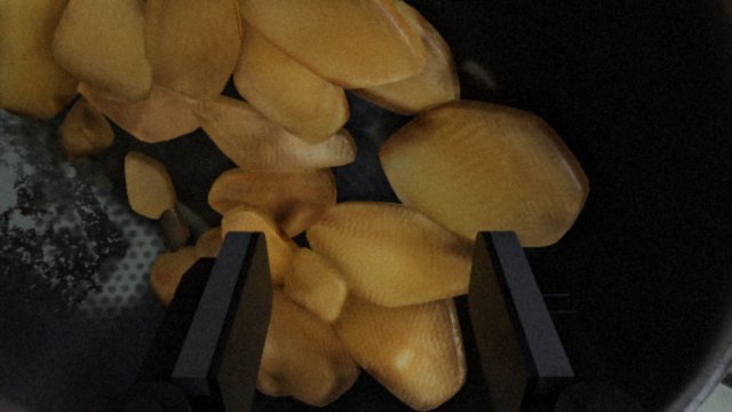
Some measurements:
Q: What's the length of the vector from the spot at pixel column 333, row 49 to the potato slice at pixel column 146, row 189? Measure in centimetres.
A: 12.4 cm.
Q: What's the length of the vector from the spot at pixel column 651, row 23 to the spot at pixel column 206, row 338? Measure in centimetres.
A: 9.6 cm.
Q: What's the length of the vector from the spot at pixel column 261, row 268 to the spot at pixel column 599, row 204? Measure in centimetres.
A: 10.0 cm.
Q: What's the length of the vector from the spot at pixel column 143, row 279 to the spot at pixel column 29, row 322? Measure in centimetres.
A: 5.4 cm.
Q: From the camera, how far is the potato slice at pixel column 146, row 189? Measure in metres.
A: 0.240 m.
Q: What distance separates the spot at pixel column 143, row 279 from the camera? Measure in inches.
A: 10.5 in.
